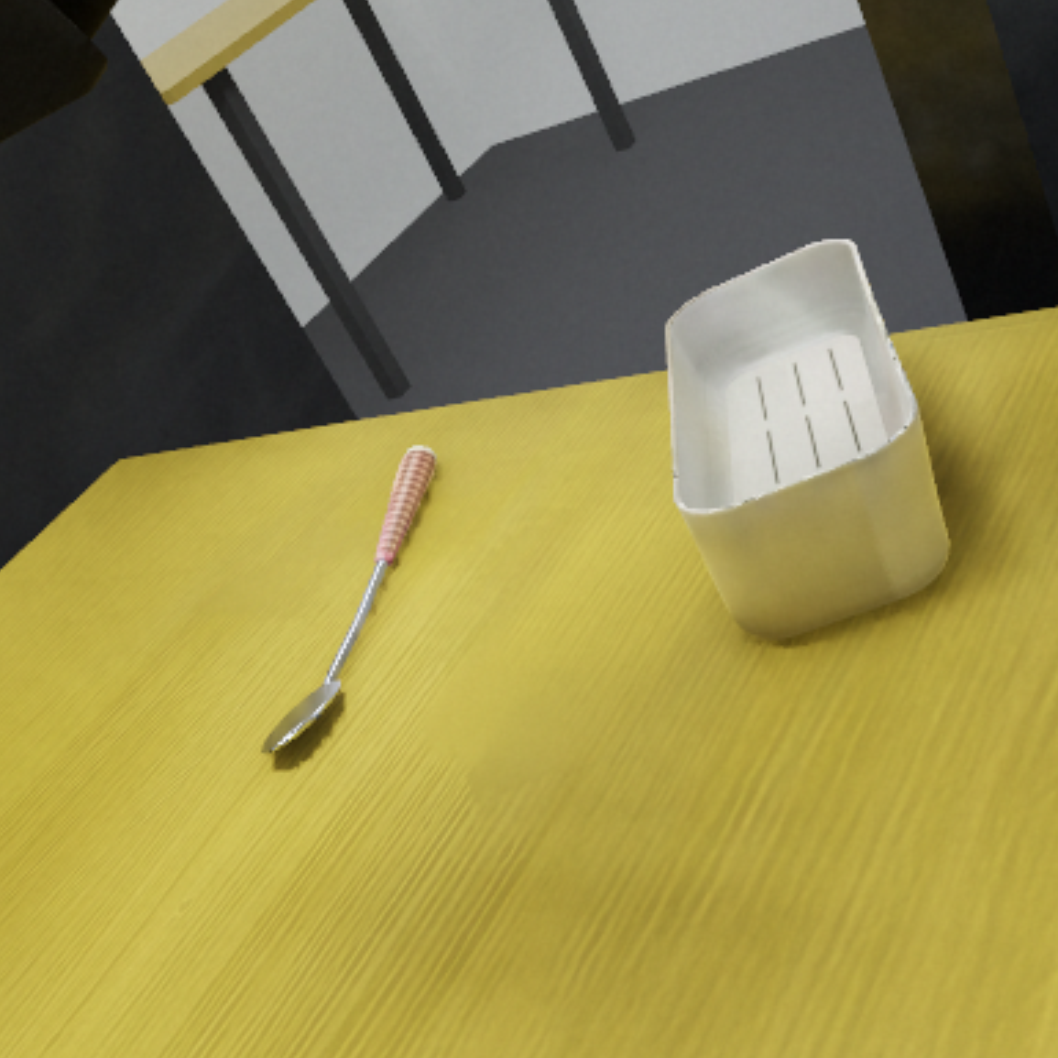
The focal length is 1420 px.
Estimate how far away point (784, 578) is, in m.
0.398
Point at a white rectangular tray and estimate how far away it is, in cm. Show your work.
Pixel: (809, 479)
Edges: (673, 492), (914, 398)
Size in the image = √((914 - 673)² + (492 - 398)²) = 259 px
Real size ≈ 7.1 cm
Distance from the camera = focal length · real size / size in the image = 1420 · 7.1 / 259 = 38.9 cm
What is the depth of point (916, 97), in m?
0.548
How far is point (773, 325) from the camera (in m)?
0.516
